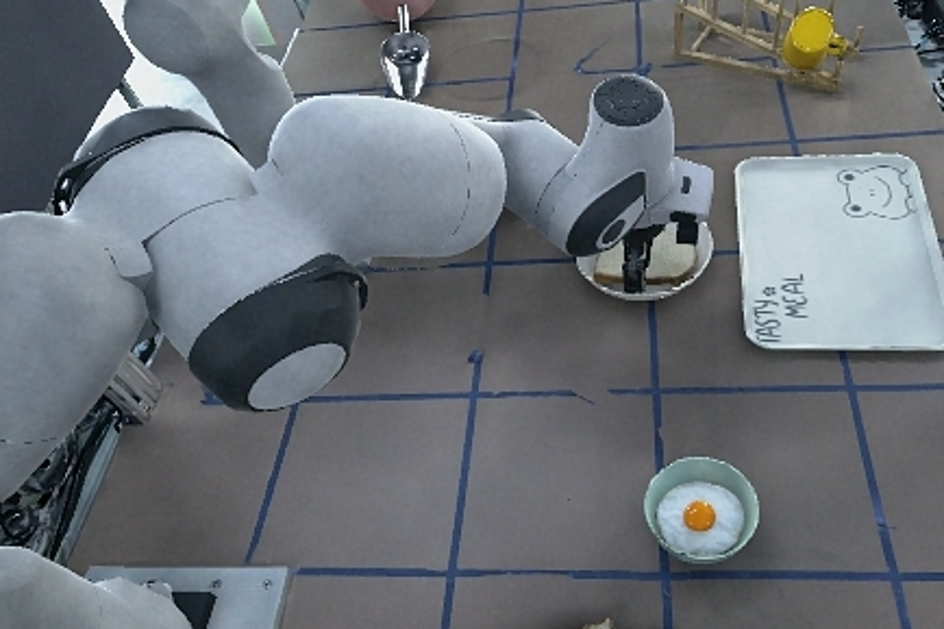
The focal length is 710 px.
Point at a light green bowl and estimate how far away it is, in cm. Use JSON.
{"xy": [651, 503], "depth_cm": 78.2}
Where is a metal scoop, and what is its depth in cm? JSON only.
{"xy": [410, 75], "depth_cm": 136.9}
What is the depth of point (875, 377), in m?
0.88
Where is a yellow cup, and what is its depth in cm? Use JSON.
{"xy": [818, 29], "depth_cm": 112.2}
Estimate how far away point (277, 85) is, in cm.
96.3
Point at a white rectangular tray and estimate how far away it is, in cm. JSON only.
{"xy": [836, 290], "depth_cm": 96.0}
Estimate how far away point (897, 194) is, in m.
1.05
